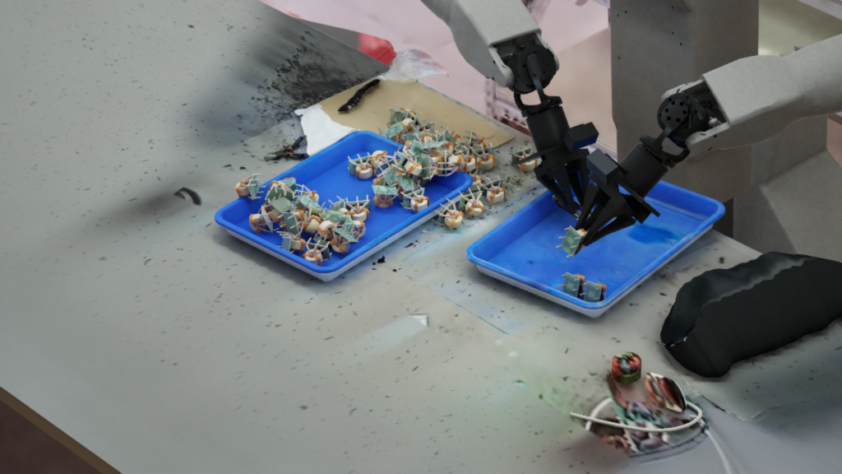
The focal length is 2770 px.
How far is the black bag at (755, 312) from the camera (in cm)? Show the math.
Real span ≈ 13.4 cm
Opposite edges: (734, 265), (773, 350)
Apparent span = √((773 − 734)² + (350 − 265)²) = 94 px
Distance from the camera = focal length × real span / apparent span = 2770 × 13.4 / 94 = 394.9 cm
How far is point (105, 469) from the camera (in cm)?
368.1
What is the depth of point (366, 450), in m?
3.651
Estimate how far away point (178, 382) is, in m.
3.805
